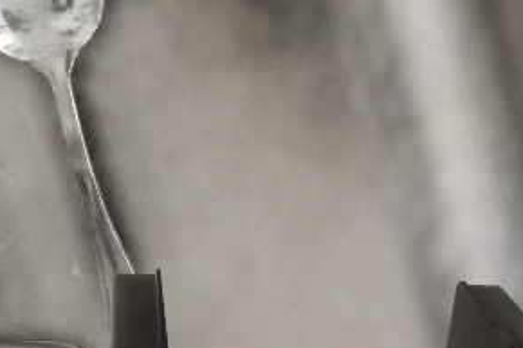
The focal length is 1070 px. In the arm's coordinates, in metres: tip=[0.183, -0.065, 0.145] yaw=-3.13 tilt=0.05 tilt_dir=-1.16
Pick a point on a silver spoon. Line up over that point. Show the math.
Silver spoon: at (58, 47)
Going straight down, the gripper lands at: (234, 120)
Gap right in the image ≈ -0.054 m
Gap up in the image ≈ 0.020 m
Image right, in the arm's axes = (cos(yaw), sin(yaw)) = (cos(-3.13), sin(-3.13)) = (-1.000, -0.012)
Image up, in the arm's axes = (-sin(yaw), cos(yaw)) = (0.012, -1.000)
Move = gap right · image right + gap up · image up = -0.054 · (-1.000, -0.012) + 0.020 · (0.012, -1.000) = (0.054, -0.019) m
New position = tip + move = (0.183, -0.065) + (0.054, -0.019) = (0.237, -0.084) m
Distance to move = √(0.054² + (-0.019)²) = 0.057 m
Already lined up (within 0.02 m)? 0.057 ≥ 0.02, so no
